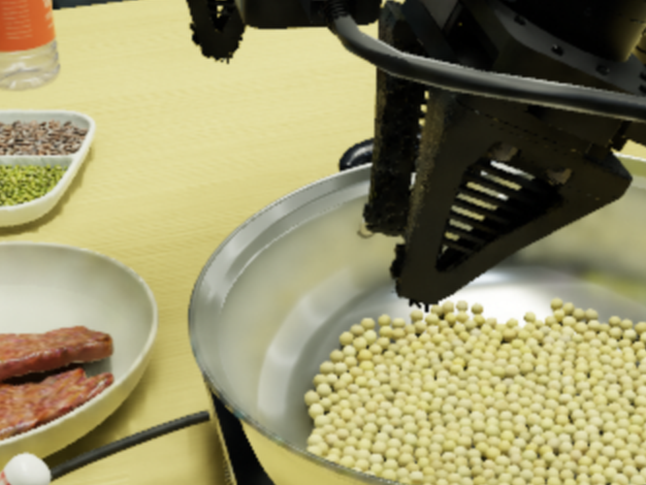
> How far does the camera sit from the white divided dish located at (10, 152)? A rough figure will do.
That's 100 cm.
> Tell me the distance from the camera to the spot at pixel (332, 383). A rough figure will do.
It's roughly 64 cm from the lens.
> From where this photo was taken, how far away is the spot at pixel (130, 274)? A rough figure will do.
Looks like 80 cm.
